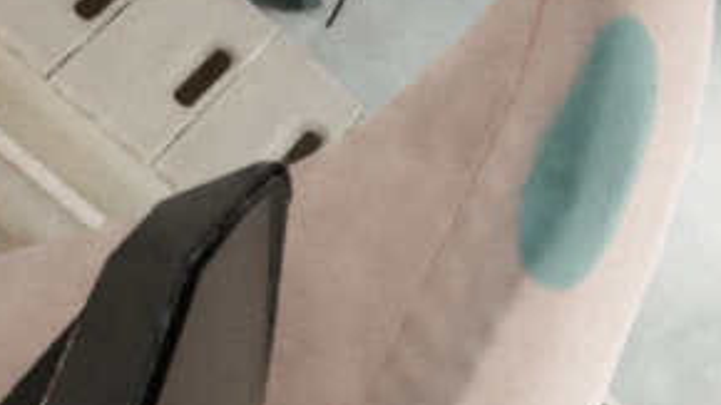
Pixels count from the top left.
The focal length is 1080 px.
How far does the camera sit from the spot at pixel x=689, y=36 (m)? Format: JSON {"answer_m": 0.134}
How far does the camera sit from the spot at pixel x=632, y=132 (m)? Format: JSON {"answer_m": 0.123}
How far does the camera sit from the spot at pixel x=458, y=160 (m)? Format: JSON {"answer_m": 0.186}
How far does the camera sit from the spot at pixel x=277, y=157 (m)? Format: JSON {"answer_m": 1.468}
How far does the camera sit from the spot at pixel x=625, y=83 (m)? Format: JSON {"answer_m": 0.122}
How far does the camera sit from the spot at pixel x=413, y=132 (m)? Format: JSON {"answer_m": 0.201}
